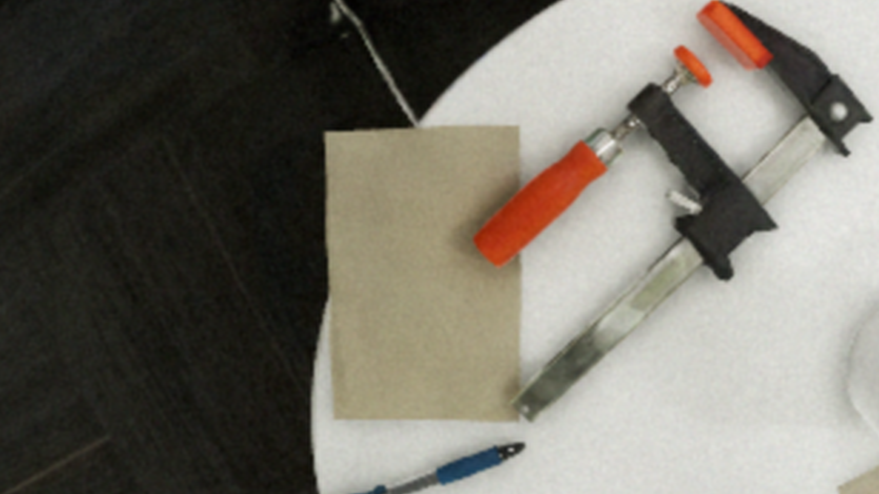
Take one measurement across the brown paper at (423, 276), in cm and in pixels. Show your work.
True size ≈ 16.6 cm
Opposite edges: (423, 125), (423, 419)
Size in the image = 419 - 125 = 294 px
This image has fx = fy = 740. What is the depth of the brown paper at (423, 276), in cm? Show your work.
Distance from the camera = focal length · true size / size in the image = 740 · 16.6 / 294 = 41.8 cm
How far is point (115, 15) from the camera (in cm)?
108.5
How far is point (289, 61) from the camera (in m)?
1.081
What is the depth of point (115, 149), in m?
1.149
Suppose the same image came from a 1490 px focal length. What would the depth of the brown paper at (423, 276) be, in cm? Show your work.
Distance from the camera = focal length · true size / size in the image = 1490 · 16.6 / 294 = 84.1 cm
